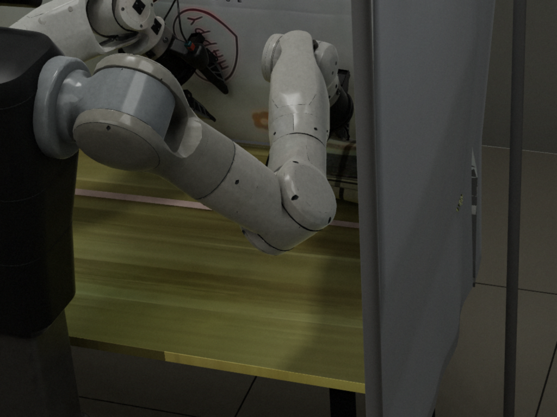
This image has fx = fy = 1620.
Question: Tell me the distance from the viewpoint to the pink ribbon located at column 159, row 199. Answer in metres.
Answer: Maybe 2.72 m.

Question: Can you tell me whether the spot at column 452, row 374 or the spot at column 172, row 308 is closer to the camera?
Answer: It looks like the spot at column 172, row 308 is nearer.

Question: Is the spot at column 44, row 98 more in the foreground than the spot at column 497, row 316? Answer yes or no.
Answer: yes

Question: Depth of the spot at column 545, row 390 from the viewer? Answer in metres.
Answer: That's 3.39 m.

Question: How far does the spot at column 353, row 281 lie from the point of view of this shot? Answer in metres.
Answer: It's 2.50 m away.

Question: Depth estimate for the spot at column 31, row 322, please. Answer in metres.
Answer: The spot at column 31, row 322 sits about 2.21 m away.

Question: Using depth, how far is the spot at column 353, row 281 from the spot at column 497, row 316? Answer in metres.
Answer: 1.19 m

